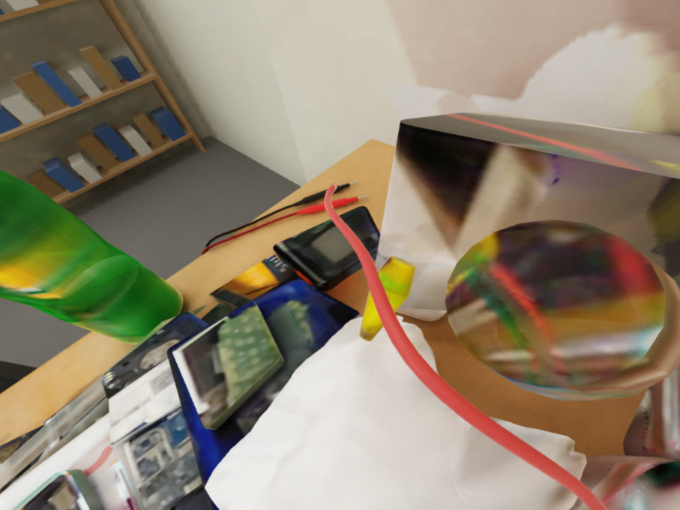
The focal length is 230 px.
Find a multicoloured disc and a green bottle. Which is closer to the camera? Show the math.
Multicoloured disc: at (593, 295), depth ≈ 5.9 cm
Green bottle: at (62, 262), depth ≈ 15.0 cm
Comparison: 5.9 < 15.0
Closer to the camera: multicoloured disc
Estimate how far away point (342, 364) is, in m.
0.138
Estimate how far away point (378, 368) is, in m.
0.135
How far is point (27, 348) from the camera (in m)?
1.210
